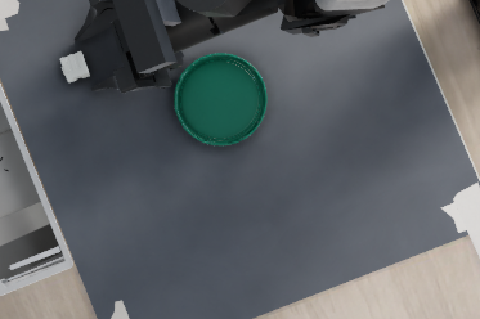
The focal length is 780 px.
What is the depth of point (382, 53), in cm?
77.6
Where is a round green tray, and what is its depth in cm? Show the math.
Location: (234, 94)
Endpoints: (173, 99), (267, 99)
Span in pixels = 267 - 173 = 94 px
Real span ≈ 9.3 cm
Distance from the camera = focal length · real span / span in pixels = 780 · 9.3 / 94 = 77.2 cm
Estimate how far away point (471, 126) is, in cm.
77.3
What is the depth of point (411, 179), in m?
0.774
